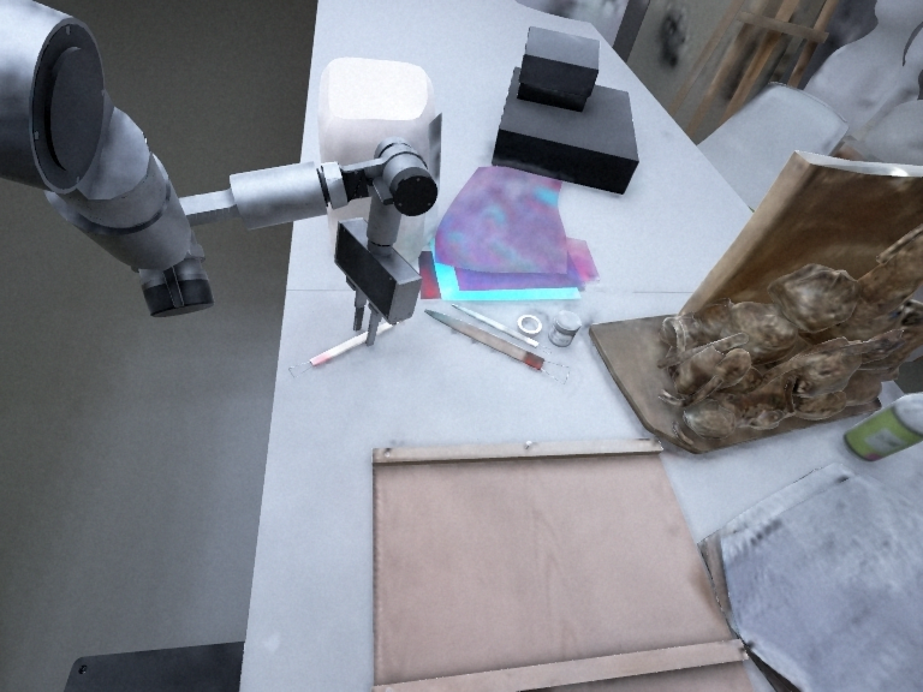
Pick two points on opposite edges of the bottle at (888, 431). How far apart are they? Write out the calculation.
True size ≈ 6.8 cm
Edges: (878, 411), (898, 451)
Size in pixels = √((898 − 878)² + (451 − 411)²) = 45 px
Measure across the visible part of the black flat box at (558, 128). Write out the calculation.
True size ≈ 35.7 cm
Edges: (502, 115), (636, 146)
Size in pixels = √((636 − 502)² + (146 − 115)²) = 138 px
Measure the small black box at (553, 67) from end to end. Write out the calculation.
True size ≈ 20.0 cm
Edges: (521, 61), (597, 77)
Size in pixels = √((597 − 521)² + (77 − 61)²) = 78 px
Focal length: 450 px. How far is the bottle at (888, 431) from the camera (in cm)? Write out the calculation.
Depth = focal length × true size / size in pixels = 450 × 6.8 / 45 = 68.0 cm
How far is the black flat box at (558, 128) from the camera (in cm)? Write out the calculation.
Depth = focal length × true size / size in pixels = 450 × 35.7 / 138 = 116.4 cm
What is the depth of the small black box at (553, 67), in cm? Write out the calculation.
Depth = focal length × true size / size in pixels = 450 × 20.0 / 78 = 115.4 cm
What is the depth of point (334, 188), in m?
0.50
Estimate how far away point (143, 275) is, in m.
0.46
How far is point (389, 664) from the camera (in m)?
0.51
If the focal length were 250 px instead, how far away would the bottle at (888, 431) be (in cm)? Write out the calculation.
Depth = focal length × true size / size in pixels = 250 × 6.8 / 45 = 37.8 cm
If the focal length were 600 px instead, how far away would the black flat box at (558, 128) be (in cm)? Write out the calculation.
Depth = focal length × true size / size in pixels = 600 × 35.7 / 138 = 155.2 cm
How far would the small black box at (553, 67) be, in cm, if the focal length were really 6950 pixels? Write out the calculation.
Depth = focal length × true size / size in pixels = 6950 × 20.0 / 78 = 1782.1 cm
